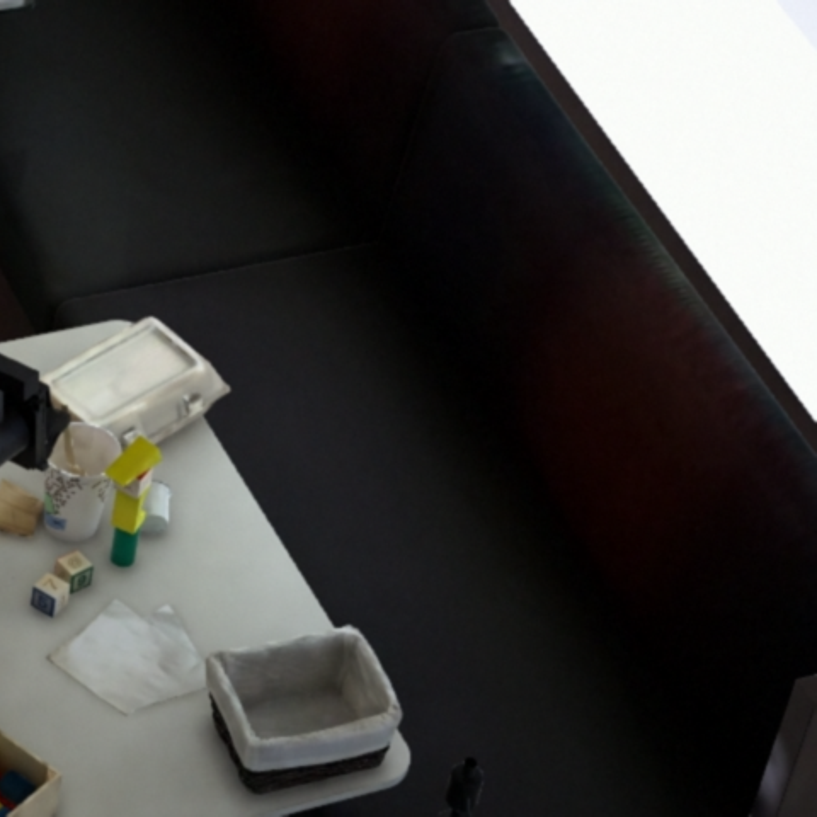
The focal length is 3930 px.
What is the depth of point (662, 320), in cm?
469.5
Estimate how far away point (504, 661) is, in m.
4.72
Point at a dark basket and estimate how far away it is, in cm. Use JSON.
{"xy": [281, 708], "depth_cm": 425.0}
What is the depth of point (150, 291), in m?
5.12
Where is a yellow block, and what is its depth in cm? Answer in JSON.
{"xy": [126, 518], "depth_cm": 432.7}
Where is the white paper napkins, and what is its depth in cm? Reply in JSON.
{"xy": [157, 671], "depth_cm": 427.2}
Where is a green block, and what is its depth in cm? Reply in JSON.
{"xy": [121, 543], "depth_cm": 435.9}
